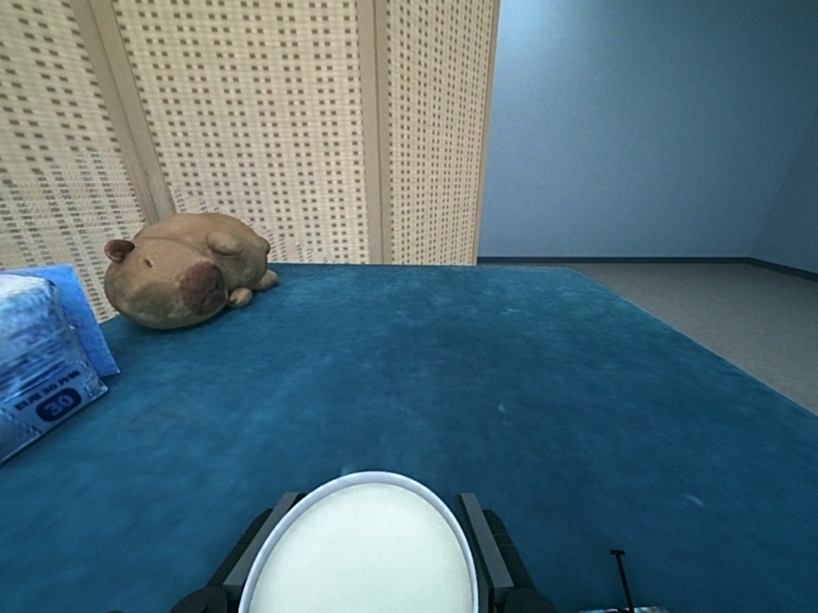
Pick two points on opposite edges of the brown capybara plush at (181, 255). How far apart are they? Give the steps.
Real span ≈ 13.3 cm
Opposite edges: (167, 216), (206, 319)
Apparent span = √((206 - 167)² + (319 - 216)²) = 110 px
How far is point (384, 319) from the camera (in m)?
0.378
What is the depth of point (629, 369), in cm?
28.1
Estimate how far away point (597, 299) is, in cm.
44.1
